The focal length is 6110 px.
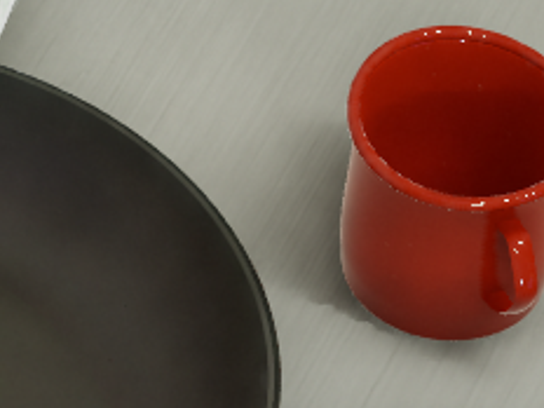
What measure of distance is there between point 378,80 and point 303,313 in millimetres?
91

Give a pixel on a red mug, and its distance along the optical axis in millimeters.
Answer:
(456, 259), 2213 millimeters

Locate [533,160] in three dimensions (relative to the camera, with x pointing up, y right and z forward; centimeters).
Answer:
(1.6, 9.7, 226.9)

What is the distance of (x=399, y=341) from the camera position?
7.375ft

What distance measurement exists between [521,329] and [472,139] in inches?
3.00

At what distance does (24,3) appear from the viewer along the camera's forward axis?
7.717ft

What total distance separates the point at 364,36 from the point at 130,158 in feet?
0.54

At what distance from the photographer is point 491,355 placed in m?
2.25

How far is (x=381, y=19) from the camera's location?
2365 millimetres

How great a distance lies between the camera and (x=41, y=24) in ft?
7.69

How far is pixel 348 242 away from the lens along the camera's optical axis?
7.367ft

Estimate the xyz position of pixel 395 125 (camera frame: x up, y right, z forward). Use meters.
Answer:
(0.029, 0.046, 2.267)

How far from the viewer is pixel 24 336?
222.3 centimetres

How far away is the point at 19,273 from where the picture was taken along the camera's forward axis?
224.5 centimetres
